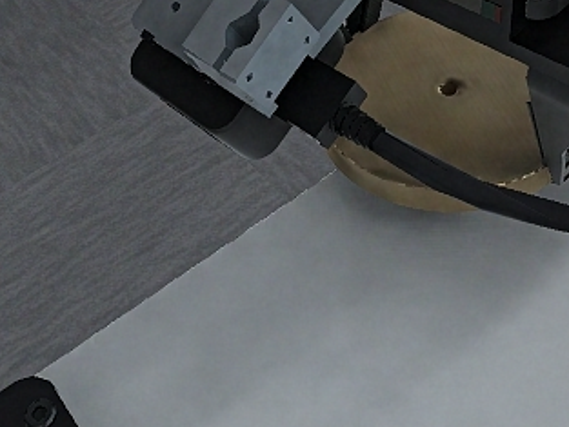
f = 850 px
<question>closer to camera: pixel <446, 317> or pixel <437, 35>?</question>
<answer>Pixel <446, 317></answer>
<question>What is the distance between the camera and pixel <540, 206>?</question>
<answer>About 175 millimetres</answer>
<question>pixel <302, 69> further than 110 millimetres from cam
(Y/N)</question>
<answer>Y</answer>
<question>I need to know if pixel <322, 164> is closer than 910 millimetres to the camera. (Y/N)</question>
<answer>N</answer>
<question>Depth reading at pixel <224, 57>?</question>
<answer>About 176 millimetres</answer>
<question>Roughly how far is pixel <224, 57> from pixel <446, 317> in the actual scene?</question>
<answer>About 135 millimetres</answer>
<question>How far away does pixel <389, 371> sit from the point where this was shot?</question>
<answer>About 267 millimetres</answer>
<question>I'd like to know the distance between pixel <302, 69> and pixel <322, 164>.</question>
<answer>About 1064 millimetres</answer>
